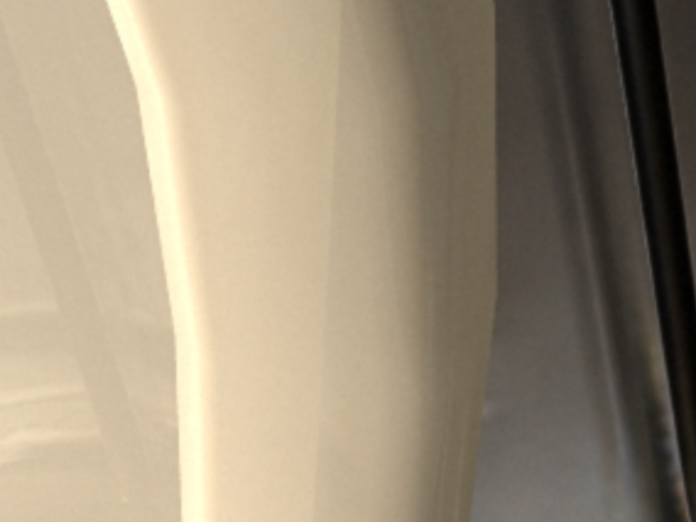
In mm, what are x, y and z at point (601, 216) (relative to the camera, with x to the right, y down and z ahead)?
(32, -5, 189)

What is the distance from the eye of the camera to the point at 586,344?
19.6cm

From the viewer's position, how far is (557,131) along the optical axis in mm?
185

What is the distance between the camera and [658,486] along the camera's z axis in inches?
8.01

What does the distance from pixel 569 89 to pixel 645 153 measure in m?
0.040

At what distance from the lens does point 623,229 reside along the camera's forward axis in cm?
18.9

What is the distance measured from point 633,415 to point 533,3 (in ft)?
0.187

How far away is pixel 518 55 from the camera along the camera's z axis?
0.182m

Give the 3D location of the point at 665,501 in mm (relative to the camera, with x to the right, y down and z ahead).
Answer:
(43, 33, 204)

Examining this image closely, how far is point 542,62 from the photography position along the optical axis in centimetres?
18.2

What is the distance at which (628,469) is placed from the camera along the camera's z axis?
0.203 m

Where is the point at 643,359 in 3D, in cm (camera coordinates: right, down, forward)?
(3.9, 1.3, 19.6)

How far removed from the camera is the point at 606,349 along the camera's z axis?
19.6 centimetres

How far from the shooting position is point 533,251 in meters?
0.192
